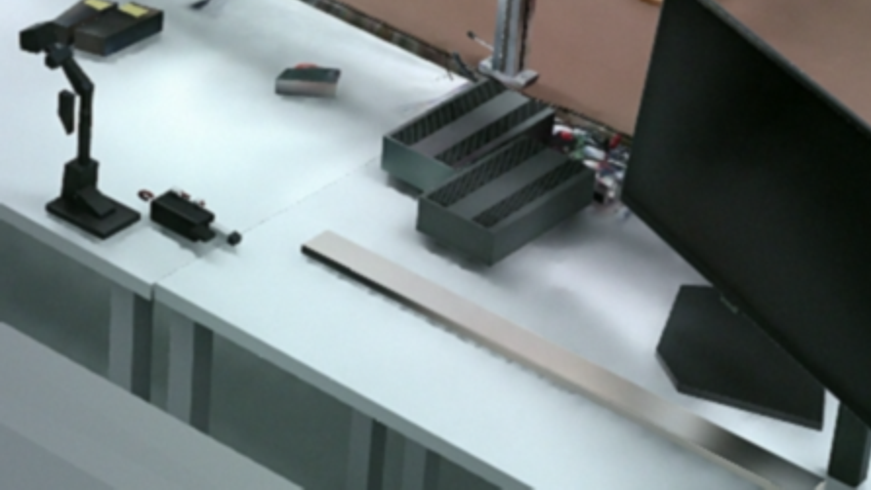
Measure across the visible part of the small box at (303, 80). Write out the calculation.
Physical size ~ 9.0 cm
Edge pixels: (275, 78), (339, 83)
Size in pixels = sqrt((339 - 275)**2 + (83 - 78)**2) = 64 px
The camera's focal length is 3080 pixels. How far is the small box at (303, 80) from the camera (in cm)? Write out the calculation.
Depth = focal length * physical size / size in pixels = 3080 * 9.0 / 64 = 433.1 cm
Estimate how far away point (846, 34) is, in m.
4.659
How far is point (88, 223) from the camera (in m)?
3.983
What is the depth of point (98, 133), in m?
4.205
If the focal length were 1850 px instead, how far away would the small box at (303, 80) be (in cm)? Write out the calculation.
Depth = focal length * physical size / size in pixels = 1850 * 9.0 / 64 = 260.2 cm
